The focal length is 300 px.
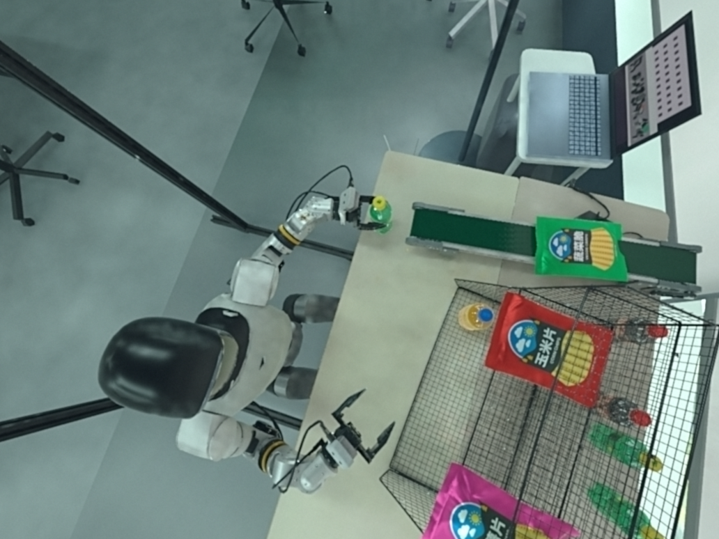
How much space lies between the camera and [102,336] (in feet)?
5.727

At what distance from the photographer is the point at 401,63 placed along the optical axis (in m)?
1.896

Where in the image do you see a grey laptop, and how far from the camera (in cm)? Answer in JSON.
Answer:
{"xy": [662, 66], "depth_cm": 87.9}

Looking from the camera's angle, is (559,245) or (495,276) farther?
(495,276)

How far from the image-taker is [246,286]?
0.549 m

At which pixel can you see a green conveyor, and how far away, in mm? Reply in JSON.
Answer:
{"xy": [432, 226], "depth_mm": 775}

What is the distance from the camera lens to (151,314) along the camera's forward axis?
173.8 cm

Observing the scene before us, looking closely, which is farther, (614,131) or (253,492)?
(253,492)

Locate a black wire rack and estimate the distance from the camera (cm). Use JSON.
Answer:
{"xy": [699, 418], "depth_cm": 34.9}

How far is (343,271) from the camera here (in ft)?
5.437

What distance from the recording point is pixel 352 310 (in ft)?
2.716

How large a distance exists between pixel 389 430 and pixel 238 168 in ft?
5.848

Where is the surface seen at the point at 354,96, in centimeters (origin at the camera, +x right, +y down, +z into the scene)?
(-2.4, -109.1, 188.3)

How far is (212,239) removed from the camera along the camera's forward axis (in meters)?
1.790

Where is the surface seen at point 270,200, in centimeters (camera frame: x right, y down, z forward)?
(-52.5, -41.3, 180.0)

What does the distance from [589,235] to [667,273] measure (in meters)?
0.202

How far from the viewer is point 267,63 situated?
201.3 centimetres

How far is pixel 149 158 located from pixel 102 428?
1516 millimetres

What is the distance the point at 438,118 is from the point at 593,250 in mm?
1400

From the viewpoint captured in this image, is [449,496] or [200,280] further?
[200,280]

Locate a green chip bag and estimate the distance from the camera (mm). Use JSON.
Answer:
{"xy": [576, 241], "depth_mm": 698}

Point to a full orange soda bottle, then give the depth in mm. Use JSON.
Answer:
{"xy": [472, 320], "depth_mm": 659}
